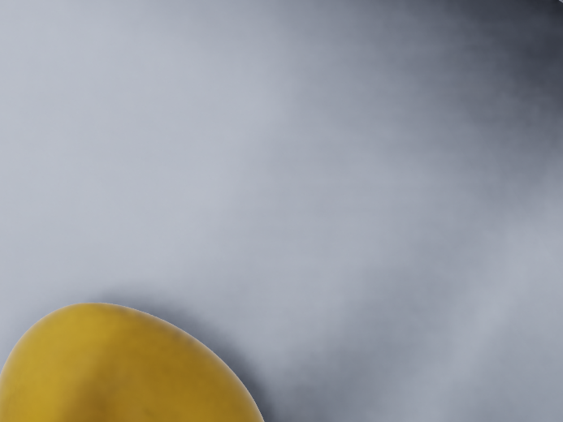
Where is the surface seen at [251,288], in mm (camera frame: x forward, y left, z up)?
(216, 8, -20)

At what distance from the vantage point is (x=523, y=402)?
0.729ft

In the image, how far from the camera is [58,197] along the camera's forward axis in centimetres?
21.1

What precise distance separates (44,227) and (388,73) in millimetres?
93

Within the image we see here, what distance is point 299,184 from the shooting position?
21.2 cm

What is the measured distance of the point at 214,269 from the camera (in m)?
0.215

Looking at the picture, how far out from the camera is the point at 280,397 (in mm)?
220

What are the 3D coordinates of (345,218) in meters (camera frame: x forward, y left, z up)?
(0.214, -0.016, -0.002)

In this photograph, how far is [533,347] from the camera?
0.220m

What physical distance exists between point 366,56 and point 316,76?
1.3cm

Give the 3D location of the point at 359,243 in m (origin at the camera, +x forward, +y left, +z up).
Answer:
(0.215, -0.020, -0.008)

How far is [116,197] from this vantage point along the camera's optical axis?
0.695ft

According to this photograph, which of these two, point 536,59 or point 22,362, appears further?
point 536,59

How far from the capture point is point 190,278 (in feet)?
0.706

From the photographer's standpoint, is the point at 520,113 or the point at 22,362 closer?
the point at 22,362

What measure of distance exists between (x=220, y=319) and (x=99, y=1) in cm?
8.3

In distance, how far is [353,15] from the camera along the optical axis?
20.7cm

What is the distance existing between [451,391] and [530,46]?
9.1cm

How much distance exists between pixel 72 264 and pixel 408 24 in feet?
0.334

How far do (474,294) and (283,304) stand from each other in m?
0.050
